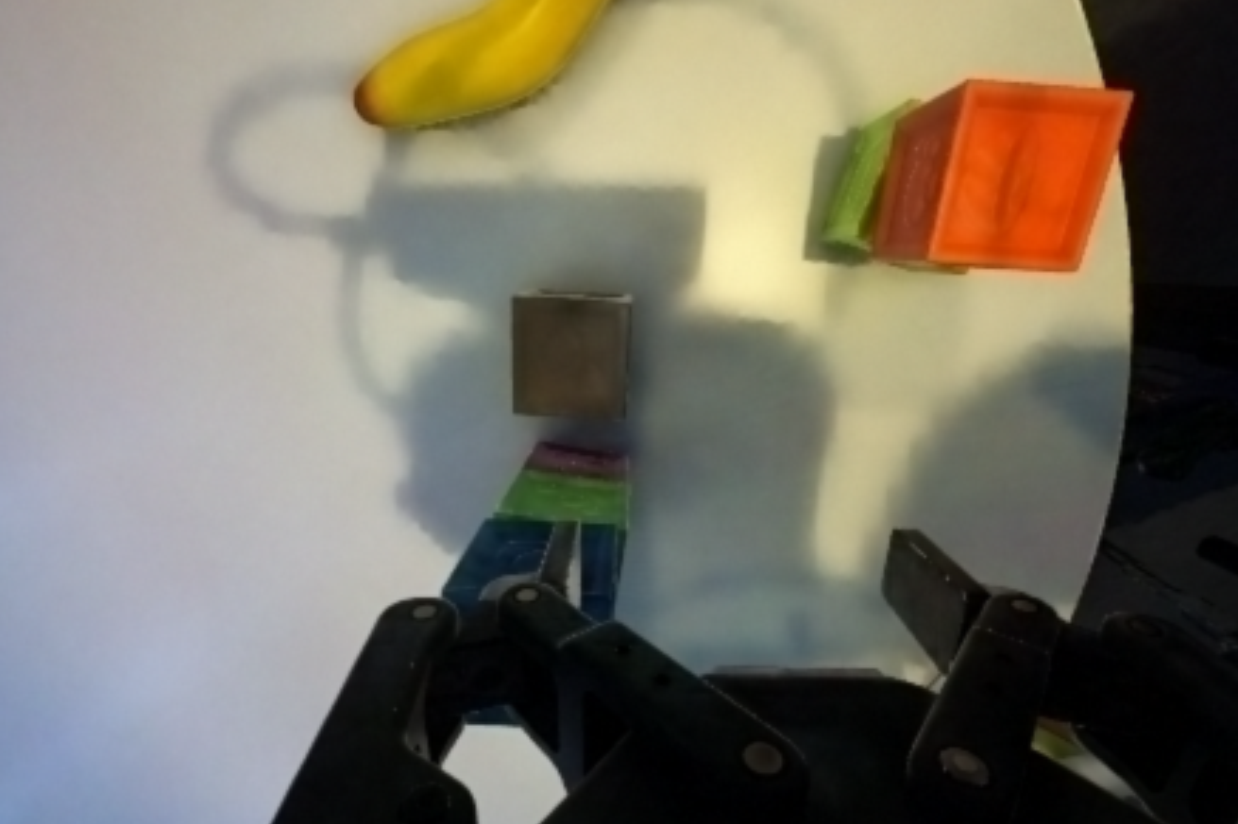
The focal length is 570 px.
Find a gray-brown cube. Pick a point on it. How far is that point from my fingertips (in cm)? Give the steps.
Where the fingertips would meet: at (727, 534), depth ≈ 17.2 cm
Gray-brown cube: at (585, 378), depth ≈ 26.5 cm
Ahead = object depth − fingertip depth = 26.5 − 17.2 = 9.3 cm
Right of the fingertips ≈ -5.1 cm
Down from the fingertips ≈ -6.2 cm
Distance = √(ahead² + right² + down²) = √(9.3² + (-5.1)² + (-6.2)²) = 12.3 cm
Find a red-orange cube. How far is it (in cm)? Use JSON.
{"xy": [964, 193], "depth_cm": 19.0}
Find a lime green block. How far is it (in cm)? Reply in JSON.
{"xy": [854, 208], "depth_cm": 25.6}
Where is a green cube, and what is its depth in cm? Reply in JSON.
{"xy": [531, 499], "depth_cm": 25.1}
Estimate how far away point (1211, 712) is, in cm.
8.9
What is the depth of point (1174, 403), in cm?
37.7
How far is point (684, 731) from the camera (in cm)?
7.5
